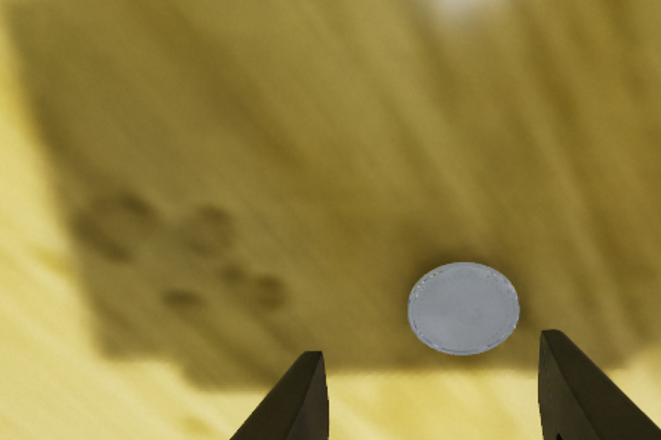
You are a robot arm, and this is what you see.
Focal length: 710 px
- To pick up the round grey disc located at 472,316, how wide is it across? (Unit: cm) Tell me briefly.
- Edge to edge, the round grey disc located at 472,316 spans 2.0 cm.
